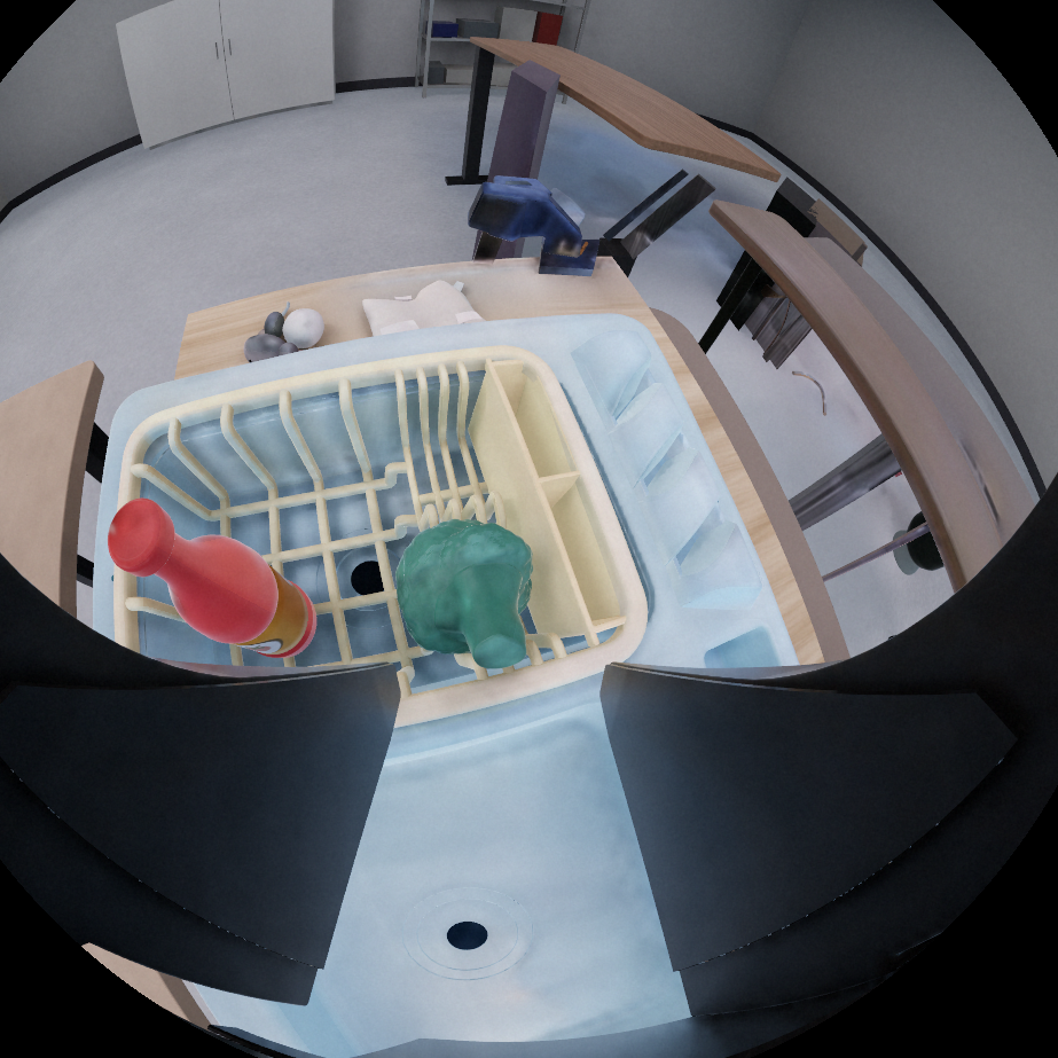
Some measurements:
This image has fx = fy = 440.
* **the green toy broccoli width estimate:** 4.5 cm
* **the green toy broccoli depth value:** 12.7 cm
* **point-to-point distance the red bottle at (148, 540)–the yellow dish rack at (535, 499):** 11.8 cm
